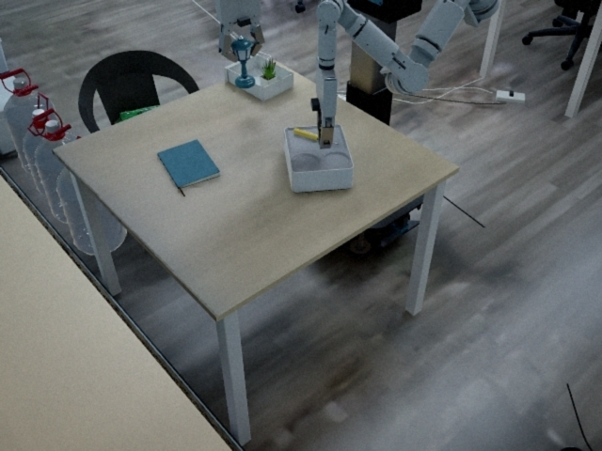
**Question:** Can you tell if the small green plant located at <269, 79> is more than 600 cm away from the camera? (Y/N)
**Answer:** N

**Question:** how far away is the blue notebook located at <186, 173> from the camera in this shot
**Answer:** 214 cm

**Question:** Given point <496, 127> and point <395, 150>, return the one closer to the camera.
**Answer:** Point <395, 150>

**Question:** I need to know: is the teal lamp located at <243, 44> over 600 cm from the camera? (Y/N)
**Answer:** N

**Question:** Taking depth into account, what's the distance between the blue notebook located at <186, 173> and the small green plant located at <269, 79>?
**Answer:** 62 cm

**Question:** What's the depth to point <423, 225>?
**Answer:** 236 cm

